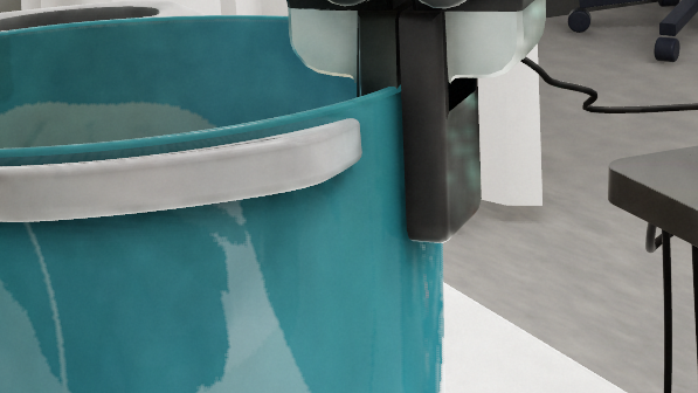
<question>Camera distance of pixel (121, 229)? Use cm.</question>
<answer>29.4 cm.</answer>
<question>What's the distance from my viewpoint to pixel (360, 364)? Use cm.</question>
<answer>31.8 cm.</answer>
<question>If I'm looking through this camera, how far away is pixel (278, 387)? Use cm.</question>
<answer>30.8 cm.</answer>
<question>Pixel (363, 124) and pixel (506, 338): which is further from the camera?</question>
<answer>Pixel (506, 338).</answer>
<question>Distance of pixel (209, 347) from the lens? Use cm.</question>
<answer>30.2 cm.</answer>
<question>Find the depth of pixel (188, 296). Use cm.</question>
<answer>29.8 cm.</answer>
